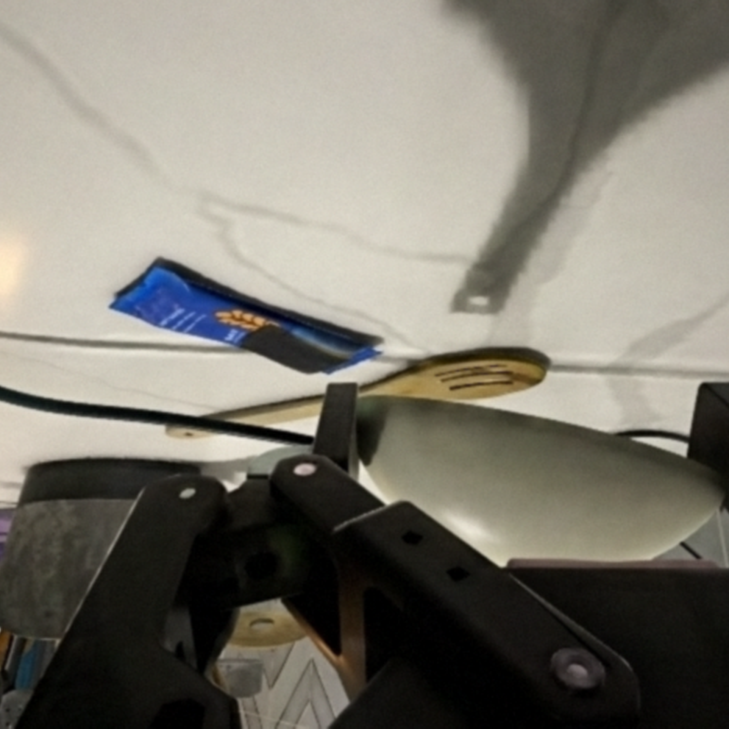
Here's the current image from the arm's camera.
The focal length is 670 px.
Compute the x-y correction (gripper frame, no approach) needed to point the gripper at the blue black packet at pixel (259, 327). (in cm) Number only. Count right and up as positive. -9.4, -3.7
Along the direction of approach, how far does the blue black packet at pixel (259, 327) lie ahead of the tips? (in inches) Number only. 6.3
